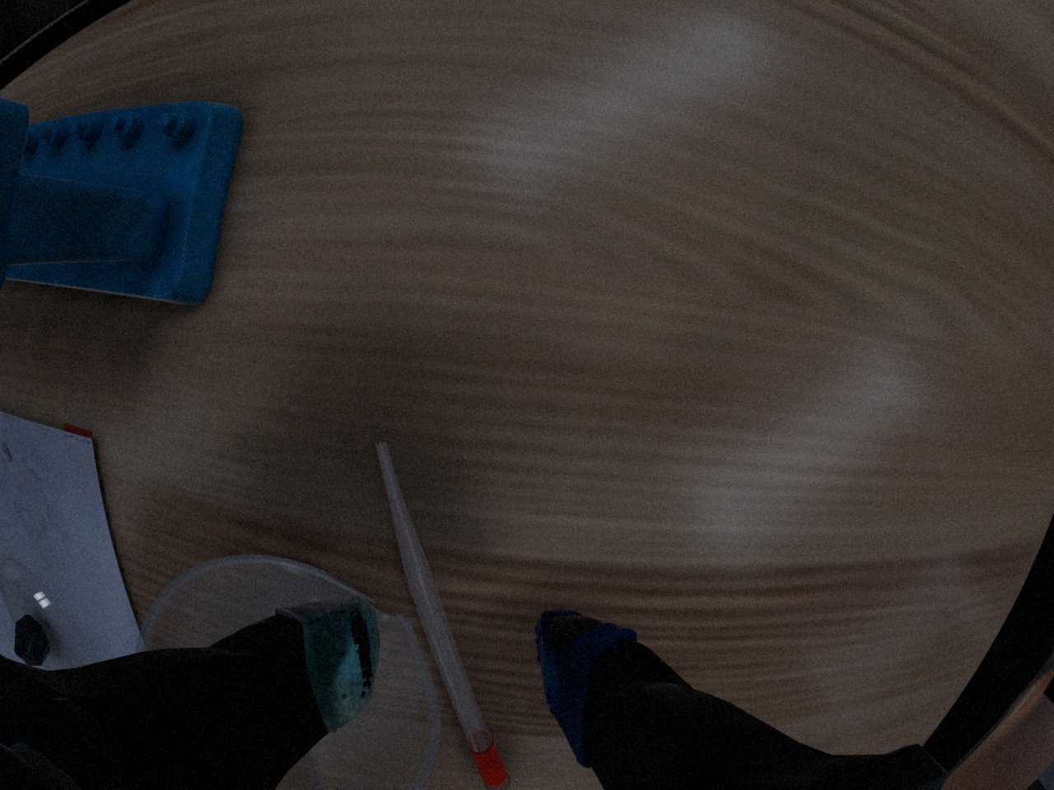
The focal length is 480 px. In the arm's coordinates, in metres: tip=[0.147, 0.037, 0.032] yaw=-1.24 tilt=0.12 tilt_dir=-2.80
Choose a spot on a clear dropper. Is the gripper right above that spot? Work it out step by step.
Clear dropper: pixel (466, 714)
Where the gripper would land: (471, 572)
Error right in the picture ≈ -0.004 m
Error up in the picture ≈ -0.052 m
Picture right, in the arm's axes = (cos(yaw), sin(yaw)) = (cos(-1.24), sin(-1.24)) = (0.325, -0.946)
Picture up, in the arm's axes = (-sin(yaw), cos(yaw)) = (0.946, 0.325)
Move = error right * picture right + error up * picture up = -0.004 * (0.325, -0.946) + (-0.052) * (0.946, 0.325) = (-0.050, -0.013) m
New position = tip + move = (0.147, 0.037) + (-0.050, -0.013) = (0.097, 0.024) m
Length of the move = sqrt((-0.050)^2 + (-0.013)^2) = 0.052 m
Lined up (within 0.02 m)? 0.052 >= 0.02, so no
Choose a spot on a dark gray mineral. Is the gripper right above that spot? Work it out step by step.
Dark gray mineral: pixel (37, 629)
Where the gripper would land: (471, 572)
Error right in the picture ≈ -0.231 m
Error up in the picture ≈ -0.069 m
Picture right, in the arm's axes = (cos(yaw), sin(yaw)) = (cos(-1.24), sin(-1.24)) = (0.325, -0.946)
Picture up, in the arm's axes = (-sin(yaw), cos(yaw)) = (0.946, 0.325)
Move = error right * picture right + error up * picture up = -0.231 * (0.325, -0.946) + (-0.069) * (0.946, 0.325) = (-0.140, 0.196) m
New position = tip + move = (0.147, 0.037) + (-0.140, 0.196) = (0.007, 0.233) m
Length of the move = sqrt((-0.140)^2 + 0.196^2) = 0.241 m
Lined up (within 0.02 m)? 0.241 >= 0.02, so no
